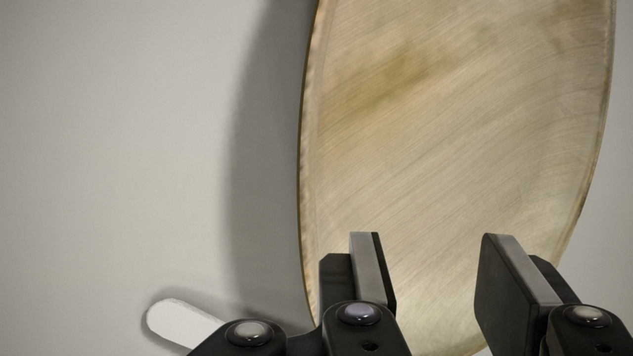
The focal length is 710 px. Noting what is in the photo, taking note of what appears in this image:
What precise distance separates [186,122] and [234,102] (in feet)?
0.068

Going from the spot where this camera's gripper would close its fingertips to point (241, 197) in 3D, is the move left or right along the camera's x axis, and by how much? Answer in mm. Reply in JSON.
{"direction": "left", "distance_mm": 52}

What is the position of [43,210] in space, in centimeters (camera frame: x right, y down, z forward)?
(-7.8, 0.9, 20.3)

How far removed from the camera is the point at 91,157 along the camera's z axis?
0.690 feet

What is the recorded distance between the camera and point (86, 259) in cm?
21.6

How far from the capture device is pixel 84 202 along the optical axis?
0.695 ft

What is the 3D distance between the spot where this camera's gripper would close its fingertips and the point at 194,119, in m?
0.103

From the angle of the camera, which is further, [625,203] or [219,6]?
[625,203]

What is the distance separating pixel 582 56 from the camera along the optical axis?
396 millimetres

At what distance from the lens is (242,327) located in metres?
0.113

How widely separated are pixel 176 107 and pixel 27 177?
5.2cm

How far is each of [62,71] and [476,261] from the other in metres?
0.242

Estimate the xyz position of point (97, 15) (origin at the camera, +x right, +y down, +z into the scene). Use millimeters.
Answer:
(-62, -46, 202)

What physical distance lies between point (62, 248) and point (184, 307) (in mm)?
49

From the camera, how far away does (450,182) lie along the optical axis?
1.138 feet

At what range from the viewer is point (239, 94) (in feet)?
0.804

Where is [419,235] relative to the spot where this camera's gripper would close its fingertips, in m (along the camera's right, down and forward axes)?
(0.023, 0.006, 0.172)

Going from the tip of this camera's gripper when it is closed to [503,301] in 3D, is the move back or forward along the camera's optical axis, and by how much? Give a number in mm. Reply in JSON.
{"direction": "back", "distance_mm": 22}

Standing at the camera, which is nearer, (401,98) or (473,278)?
(401,98)

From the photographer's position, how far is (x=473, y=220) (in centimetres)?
36.6

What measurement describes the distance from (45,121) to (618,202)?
436 mm

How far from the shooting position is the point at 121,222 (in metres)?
0.222

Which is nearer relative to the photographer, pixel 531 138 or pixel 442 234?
pixel 442 234

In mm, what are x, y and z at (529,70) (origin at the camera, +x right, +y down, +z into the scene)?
(113, -57, 378)

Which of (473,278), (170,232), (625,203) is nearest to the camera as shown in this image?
(170,232)

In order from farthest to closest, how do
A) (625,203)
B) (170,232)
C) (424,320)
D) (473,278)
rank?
(625,203), (473,278), (424,320), (170,232)

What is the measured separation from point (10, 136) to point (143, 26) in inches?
2.00
